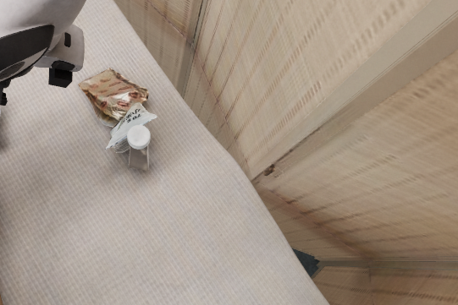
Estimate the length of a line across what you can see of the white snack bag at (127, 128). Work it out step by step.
True size: about 10.3 cm
Edge pixels: (112, 147), (145, 109)
Apparent size = sqrt((145 - 112)^2 + (147 - 109)^2) = 50 px
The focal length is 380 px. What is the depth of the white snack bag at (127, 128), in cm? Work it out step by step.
Distance = focal length * true size / apparent size = 380 * 10.3 / 50 = 78.3 cm
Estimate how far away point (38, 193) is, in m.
0.767
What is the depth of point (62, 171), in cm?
78.9
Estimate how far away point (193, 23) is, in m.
1.142
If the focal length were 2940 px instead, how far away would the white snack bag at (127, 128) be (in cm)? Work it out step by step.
Distance = focal length * true size / apparent size = 2940 * 10.3 / 50 = 605.6 cm
